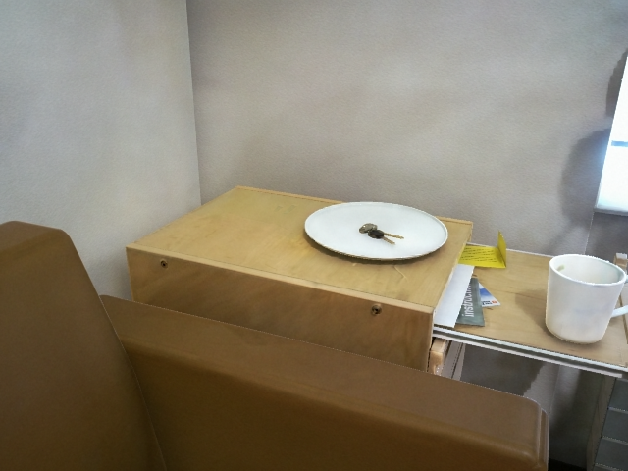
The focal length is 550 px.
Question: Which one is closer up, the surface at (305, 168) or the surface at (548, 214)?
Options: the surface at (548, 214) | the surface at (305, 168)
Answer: the surface at (548, 214)

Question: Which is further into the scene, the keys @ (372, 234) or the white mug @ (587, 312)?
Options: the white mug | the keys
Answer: the keys

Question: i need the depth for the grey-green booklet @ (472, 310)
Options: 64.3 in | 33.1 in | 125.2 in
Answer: 33.1 in

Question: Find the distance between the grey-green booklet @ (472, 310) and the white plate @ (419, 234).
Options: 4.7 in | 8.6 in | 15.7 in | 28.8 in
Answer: 8.6 in

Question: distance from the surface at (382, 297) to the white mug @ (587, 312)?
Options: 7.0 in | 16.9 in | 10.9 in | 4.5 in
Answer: 10.9 in

